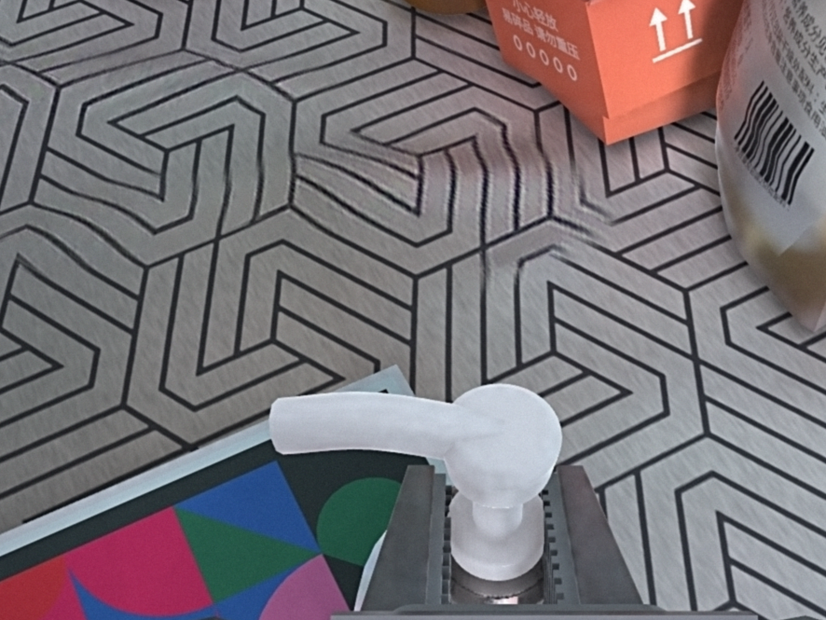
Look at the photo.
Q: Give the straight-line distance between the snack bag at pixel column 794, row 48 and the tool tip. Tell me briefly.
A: About 23.1cm.
